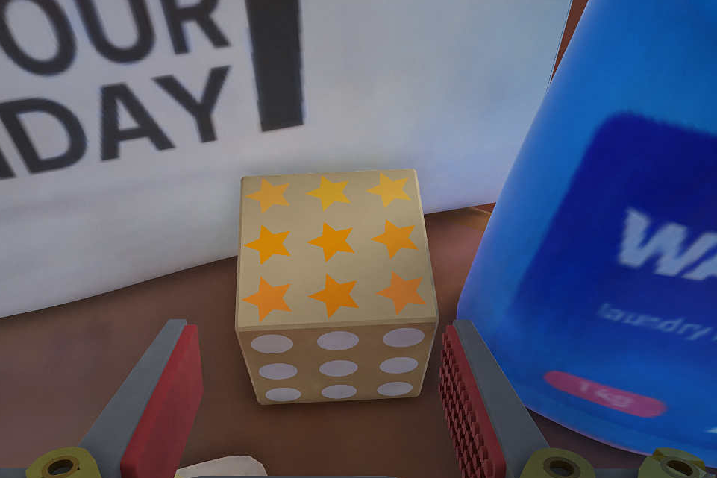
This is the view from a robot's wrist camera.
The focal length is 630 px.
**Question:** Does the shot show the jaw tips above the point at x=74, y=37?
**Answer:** No.

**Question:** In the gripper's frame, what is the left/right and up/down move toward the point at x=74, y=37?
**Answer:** Left by 2.4 inches, then up by 3.2 inches.

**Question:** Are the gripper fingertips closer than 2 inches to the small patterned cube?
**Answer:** Yes.

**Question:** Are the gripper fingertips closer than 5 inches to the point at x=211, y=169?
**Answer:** Yes.

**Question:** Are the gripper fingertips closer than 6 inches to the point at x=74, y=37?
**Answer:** Yes.

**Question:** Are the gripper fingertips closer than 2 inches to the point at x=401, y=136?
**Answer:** No.

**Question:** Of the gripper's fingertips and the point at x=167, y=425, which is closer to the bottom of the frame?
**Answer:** The point at x=167, y=425.

